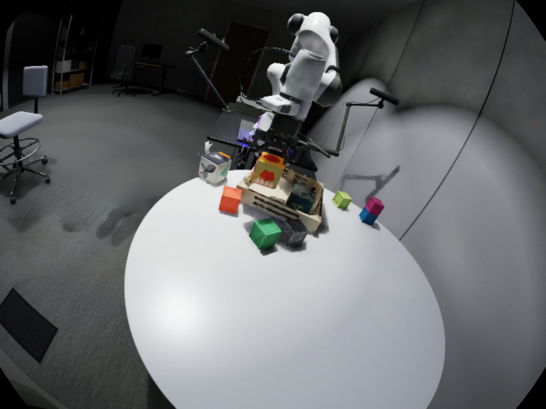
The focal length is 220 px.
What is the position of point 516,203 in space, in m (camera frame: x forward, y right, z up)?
(0.422, 0.853, 0.004)

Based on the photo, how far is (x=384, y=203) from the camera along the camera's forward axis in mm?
1304

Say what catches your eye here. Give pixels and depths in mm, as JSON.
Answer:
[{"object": "chair", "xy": [47, 178], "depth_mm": 1147}, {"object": "pink block", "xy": [372, 207], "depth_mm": 832}, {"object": "green block", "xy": [266, 238], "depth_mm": 538}, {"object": "orange block", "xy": [230, 201], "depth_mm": 609}, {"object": "grey block", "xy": [298, 233], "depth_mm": 588}, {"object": "patterned block", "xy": [268, 173], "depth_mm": 610}]

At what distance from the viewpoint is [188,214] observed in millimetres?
561

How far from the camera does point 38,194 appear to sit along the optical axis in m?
1.040

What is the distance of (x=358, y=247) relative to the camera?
714 mm

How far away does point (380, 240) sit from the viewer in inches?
31.84

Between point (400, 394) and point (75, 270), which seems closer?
point (400, 394)

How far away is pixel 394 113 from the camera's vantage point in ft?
4.710

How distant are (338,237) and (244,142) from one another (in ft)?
1.994

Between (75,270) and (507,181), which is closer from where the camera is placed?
(507,181)

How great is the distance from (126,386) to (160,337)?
0.772 m

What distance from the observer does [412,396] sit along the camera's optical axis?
11.42 inches

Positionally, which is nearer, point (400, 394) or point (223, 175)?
point (400, 394)

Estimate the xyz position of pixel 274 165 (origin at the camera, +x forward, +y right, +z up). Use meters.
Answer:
(0.600, 0.005, 0.109)

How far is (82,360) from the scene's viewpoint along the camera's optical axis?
535mm

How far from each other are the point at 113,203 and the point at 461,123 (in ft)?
7.508

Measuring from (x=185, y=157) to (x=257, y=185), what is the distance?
1.804m
